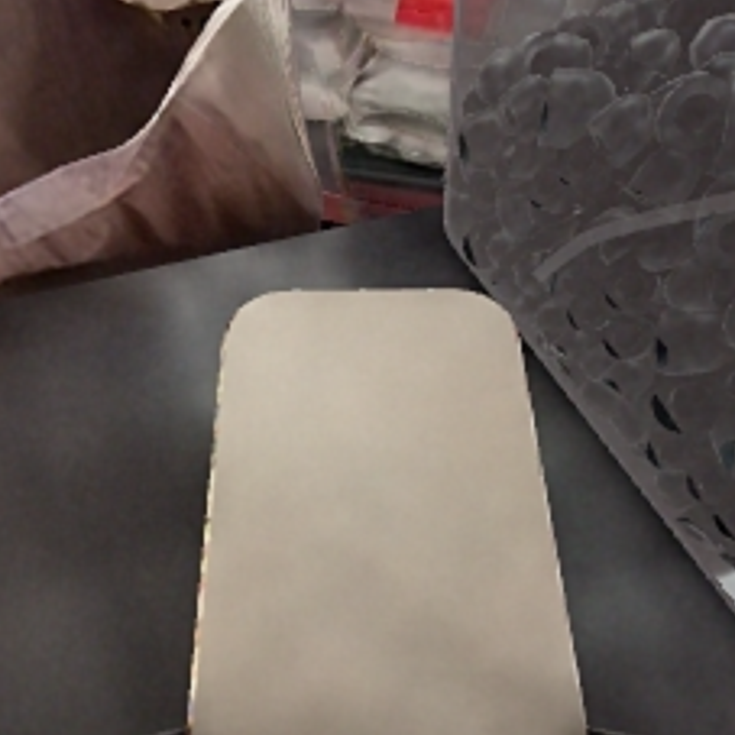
1. Work out which of the point at (30, 590) and the phone at (370, 477) is closer to the camera.
The phone at (370, 477) is nearer the lens.
2. What depth would a depth sensor at the camera report for the point at (247, 309)?
About 12.9 centimetres.
3. Depth comparison between the point at (63, 189) and the point at (616, 620): which is farther?
It would be the point at (63, 189).
4. Compare the depth of the point at (361, 85) and the point at (645, 633); which is closer to the camera?
The point at (645, 633) is nearer.
